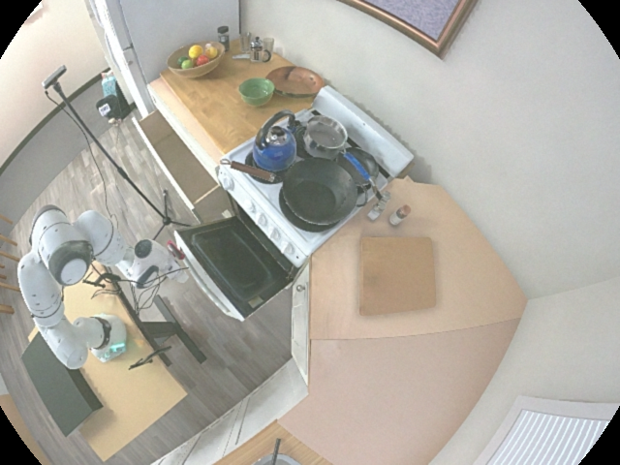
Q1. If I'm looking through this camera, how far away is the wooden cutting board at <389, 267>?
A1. ~80 centimetres

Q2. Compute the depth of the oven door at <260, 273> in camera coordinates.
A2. ~116 centimetres

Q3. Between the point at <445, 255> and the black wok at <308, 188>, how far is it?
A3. ~61 centimetres

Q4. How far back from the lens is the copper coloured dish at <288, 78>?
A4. ~108 centimetres

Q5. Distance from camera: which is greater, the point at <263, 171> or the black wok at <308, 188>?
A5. the black wok at <308, 188>

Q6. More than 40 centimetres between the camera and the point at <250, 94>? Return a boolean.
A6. true

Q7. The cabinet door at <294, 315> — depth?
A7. ~142 centimetres

